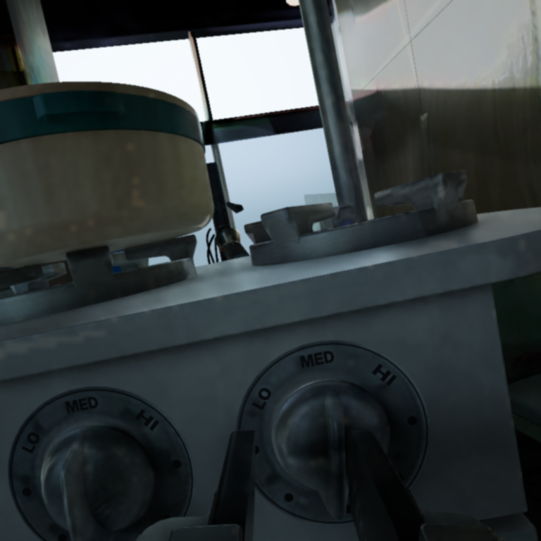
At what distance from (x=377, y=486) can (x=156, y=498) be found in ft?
0.264

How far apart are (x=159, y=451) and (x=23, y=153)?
0.118 m

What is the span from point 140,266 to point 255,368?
0.201 meters

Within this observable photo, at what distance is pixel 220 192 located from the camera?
1.896m

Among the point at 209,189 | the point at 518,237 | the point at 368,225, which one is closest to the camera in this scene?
the point at 518,237

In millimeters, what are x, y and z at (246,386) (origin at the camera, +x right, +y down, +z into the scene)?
(-7, 36, 115)

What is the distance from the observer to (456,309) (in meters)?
0.112

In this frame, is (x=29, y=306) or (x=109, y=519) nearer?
(x=109, y=519)

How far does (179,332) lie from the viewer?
11.0 centimetres

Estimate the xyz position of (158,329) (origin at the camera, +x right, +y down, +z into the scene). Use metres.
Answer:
(-0.033, 0.017, 0.110)

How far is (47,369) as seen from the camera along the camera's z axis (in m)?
0.112

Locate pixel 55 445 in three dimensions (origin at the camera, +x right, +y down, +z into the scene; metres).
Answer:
(-0.067, 0.055, 0.117)

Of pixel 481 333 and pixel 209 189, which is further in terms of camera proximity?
pixel 209 189

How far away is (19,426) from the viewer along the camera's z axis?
0.118 m

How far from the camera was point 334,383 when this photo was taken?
113 millimetres

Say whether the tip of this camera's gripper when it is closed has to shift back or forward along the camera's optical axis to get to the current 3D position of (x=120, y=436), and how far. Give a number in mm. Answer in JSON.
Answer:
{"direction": "forward", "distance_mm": 18}

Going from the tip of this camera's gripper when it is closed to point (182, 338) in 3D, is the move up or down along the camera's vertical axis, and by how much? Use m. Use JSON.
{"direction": "up", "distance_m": 0.031}

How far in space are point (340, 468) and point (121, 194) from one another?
4.92 inches

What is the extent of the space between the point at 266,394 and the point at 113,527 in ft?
0.197

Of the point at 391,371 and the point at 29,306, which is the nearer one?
the point at 391,371

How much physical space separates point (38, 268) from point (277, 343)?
0.550 feet

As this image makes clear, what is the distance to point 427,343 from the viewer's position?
11.3 centimetres

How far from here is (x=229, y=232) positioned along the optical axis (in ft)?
5.725

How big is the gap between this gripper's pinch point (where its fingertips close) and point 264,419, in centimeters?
2.2

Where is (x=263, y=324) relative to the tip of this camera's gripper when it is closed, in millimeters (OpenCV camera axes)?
(-10, -36, 12)

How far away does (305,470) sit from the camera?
0.107 metres

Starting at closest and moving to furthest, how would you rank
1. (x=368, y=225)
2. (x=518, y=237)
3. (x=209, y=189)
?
(x=518, y=237) < (x=368, y=225) < (x=209, y=189)
